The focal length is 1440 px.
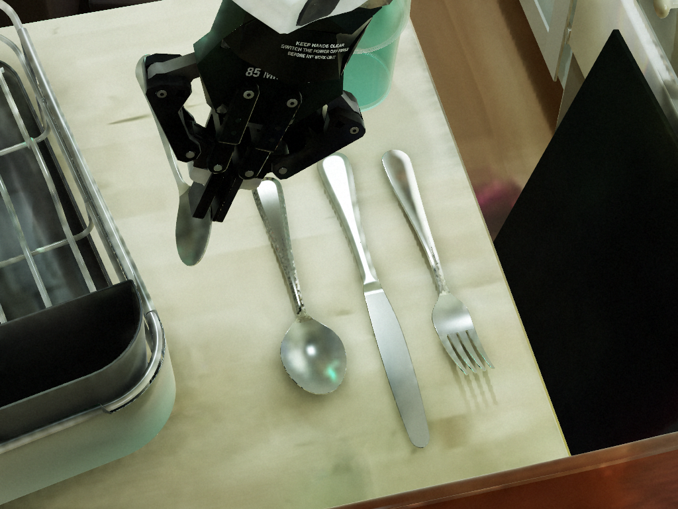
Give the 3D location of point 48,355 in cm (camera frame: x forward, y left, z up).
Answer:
(86.1, 17.4, -6.0)

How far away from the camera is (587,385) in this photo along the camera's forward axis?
186.6 centimetres

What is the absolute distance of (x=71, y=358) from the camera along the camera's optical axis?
0.874 metres

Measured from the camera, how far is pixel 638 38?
68.15 inches

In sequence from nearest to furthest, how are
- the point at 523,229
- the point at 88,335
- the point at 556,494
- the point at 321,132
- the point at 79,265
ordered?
1. the point at 556,494
2. the point at 321,132
3. the point at 88,335
4. the point at 79,265
5. the point at 523,229

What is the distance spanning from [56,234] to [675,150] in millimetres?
868

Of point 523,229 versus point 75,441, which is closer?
point 75,441

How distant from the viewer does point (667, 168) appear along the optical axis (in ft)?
5.473

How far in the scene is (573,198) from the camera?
1862 millimetres

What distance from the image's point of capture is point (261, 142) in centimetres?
79.0

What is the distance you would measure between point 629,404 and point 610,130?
13.29 inches

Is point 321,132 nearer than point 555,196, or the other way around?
point 321,132

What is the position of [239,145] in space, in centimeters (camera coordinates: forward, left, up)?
(82.0, 5.7, 6.2)

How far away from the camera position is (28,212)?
1028 millimetres

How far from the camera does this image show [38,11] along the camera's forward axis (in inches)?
77.71

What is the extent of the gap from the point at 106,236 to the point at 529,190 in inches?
42.53

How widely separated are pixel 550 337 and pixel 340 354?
3.315 feet
